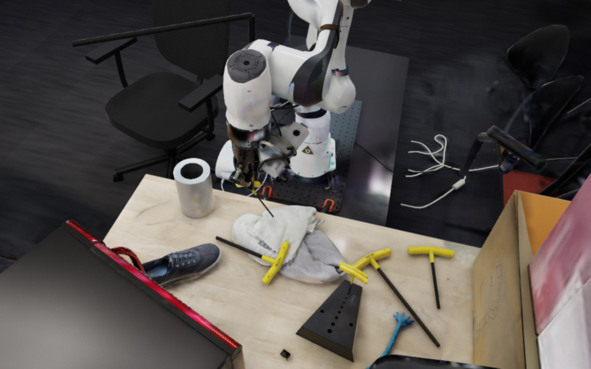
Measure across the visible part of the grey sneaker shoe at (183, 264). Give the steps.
Real size: about 8.2 cm
Edge pixels: (179, 250), (188, 280)
Size in pixels = sqrt((188 - 179)^2 + (280 - 250)^2) = 31 px
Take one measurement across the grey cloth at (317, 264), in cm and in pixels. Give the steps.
Real size: about 13.6 cm
Edge pixels: (297, 249), (337, 279)
Size in pixels = sqrt((337 - 297)^2 + (279 - 249)^2) = 50 px
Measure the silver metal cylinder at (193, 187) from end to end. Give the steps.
Real size: about 18.0 cm
Edge pixels: (189, 158), (199, 218)
Size in pixels = sqrt((199 - 189)^2 + (218 - 158)^2) = 61 px
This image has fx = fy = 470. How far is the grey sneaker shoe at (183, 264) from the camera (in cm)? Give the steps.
Distance from the camera = focal length * real size / size in pixels = 470 * 8.2 / 31 = 124.3 cm
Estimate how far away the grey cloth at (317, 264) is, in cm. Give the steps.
Distance from the camera = focal length * real size / size in pixels = 470 * 13.6 / 50 = 127.8 cm
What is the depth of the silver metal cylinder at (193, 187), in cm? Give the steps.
Distance from the camera = focal length * real size / size in pixels = 470 * 18.0 / 61 = 138.7 cm
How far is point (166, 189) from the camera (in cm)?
145.5
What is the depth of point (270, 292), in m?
1.236
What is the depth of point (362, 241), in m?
1.358
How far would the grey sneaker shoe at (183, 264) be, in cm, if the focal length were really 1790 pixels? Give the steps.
Distance from the camera = focal length * real size / size in pixels = 1790 * 8.2 / 31 = 473.5 cm
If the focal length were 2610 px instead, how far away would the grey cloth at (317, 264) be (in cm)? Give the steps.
Distance from the camera = focal length * real size / size in pixels = 2610 * 13.6 / 50 = 709.9 cm
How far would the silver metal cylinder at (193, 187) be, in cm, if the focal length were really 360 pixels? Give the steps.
Distance from the camera = focal length * real size / size in pixels = 360 * 18.0 / 61 = 106.2 cm
